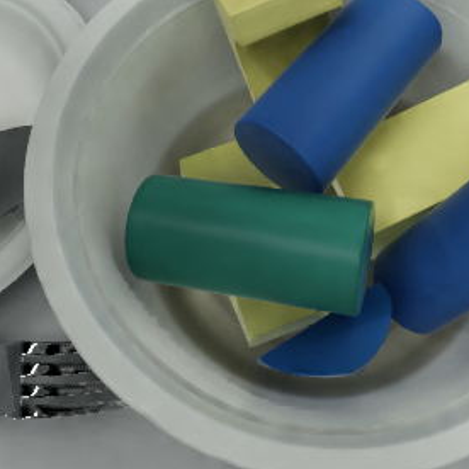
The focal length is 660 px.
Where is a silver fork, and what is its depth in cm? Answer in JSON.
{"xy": [2, 366], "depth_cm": 19.2}
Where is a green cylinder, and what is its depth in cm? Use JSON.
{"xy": [182, 238], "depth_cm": 16.1}
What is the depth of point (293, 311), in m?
0.18
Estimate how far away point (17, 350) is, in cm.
19.4
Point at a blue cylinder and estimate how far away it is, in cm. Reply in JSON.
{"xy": [459, 276], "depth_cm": 15.9}
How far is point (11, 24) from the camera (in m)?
0.24
